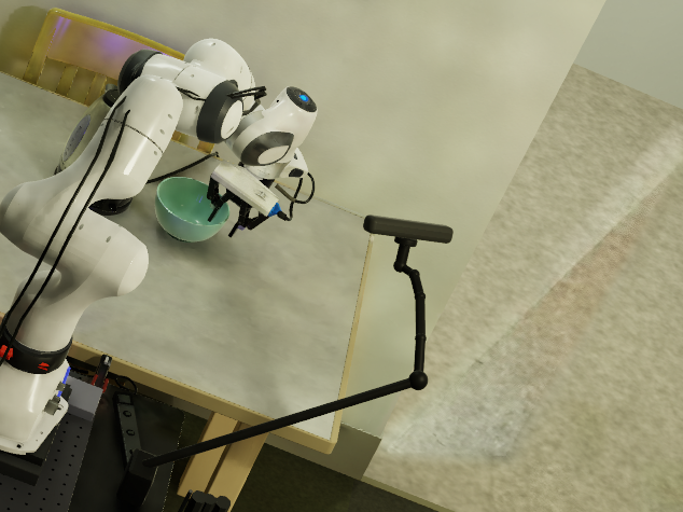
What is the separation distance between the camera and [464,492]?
5335 millimetres

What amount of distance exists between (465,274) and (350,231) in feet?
4.890

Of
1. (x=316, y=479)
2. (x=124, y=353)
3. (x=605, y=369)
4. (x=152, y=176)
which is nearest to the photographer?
(x=124, y=353)

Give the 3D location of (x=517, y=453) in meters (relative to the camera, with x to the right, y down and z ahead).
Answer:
(0.433, 0.484, 5.530)

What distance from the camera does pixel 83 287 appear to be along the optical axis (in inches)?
140.56

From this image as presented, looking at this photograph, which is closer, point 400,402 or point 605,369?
point 400,402

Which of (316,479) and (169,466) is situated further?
(316,479)

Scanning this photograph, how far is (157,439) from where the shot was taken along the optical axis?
3.921 m

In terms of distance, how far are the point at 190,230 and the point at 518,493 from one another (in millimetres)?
1456

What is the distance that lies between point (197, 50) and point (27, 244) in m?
0.473

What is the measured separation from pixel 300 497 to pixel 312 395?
0.995 metres

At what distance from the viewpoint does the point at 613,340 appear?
239.54 inches

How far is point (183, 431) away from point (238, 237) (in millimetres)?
819

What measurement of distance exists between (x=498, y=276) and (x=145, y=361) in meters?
2.224

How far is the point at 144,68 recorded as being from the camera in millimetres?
3716

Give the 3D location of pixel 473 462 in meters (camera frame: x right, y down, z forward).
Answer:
(0.319, 0.499, 5.434)

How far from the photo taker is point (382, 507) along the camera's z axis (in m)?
5.175

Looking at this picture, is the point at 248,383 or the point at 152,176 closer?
the point at 248,383

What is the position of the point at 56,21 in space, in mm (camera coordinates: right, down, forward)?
(-579, -477, 4573)

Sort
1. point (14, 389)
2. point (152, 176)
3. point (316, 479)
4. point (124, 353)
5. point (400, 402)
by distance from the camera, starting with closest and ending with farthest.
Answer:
point (14, 389) < point (124, 353) < point (152, 176) < point (316, 479) < point (400, 402)

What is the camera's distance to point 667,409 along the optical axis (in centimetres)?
592.5

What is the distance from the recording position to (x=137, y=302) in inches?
163.73

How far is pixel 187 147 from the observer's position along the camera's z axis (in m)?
4.624
